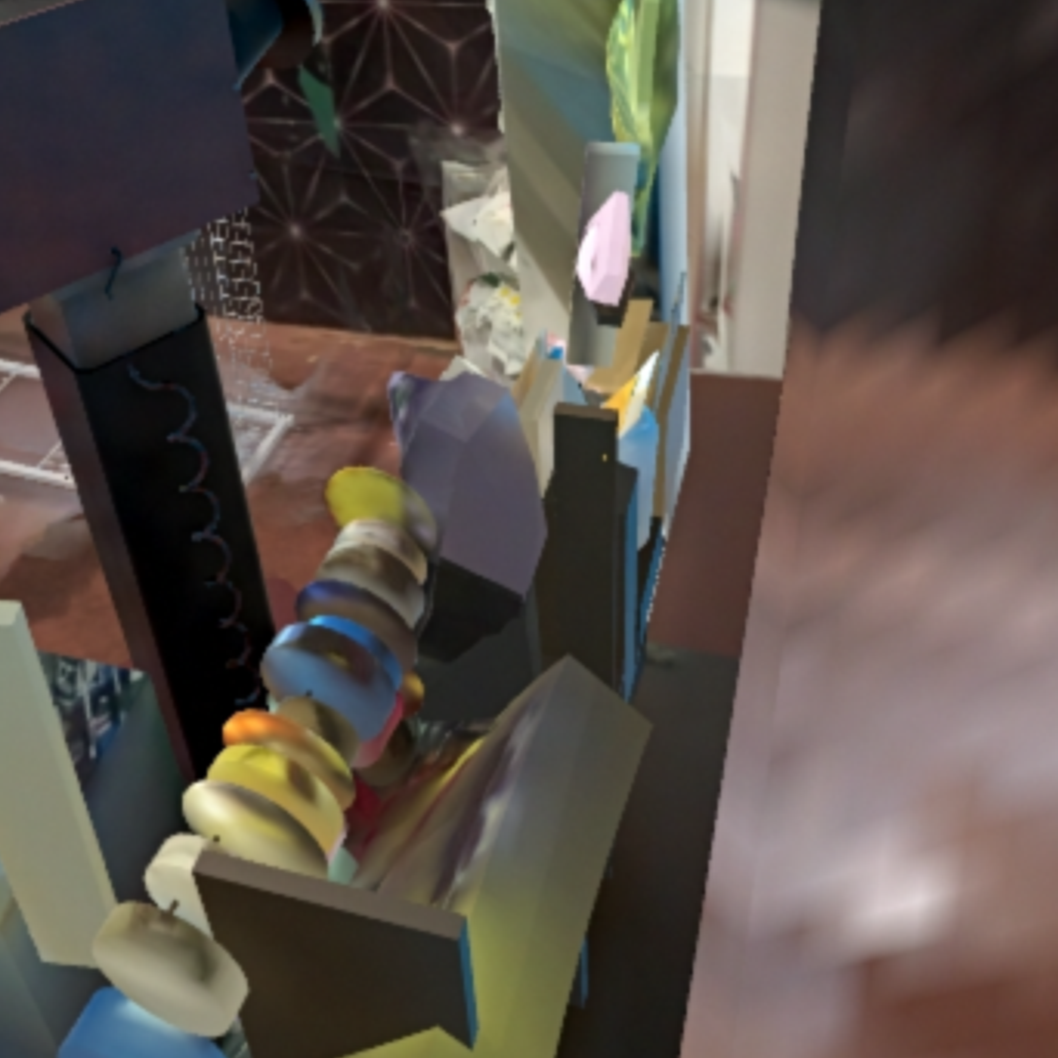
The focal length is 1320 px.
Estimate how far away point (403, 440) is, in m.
1.27
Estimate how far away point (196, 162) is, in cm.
131.2
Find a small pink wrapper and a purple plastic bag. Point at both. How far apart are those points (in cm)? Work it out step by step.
Small pink wrapper: pixel (604, 264), depth ~ 110.1 cm
Purple plastic bag: pixel (474, 481), depth ~ 123.8 cm
Gap across the image ~ 21.8 cm
Depth gap = 123.8 - 110.1 = 13.7 cm
Total distance = sqrt(gap across the image**2 + depth gap**2) = sqrt(21.8**2 + 13.7**2) = 25.7 cm
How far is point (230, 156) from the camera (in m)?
1.33
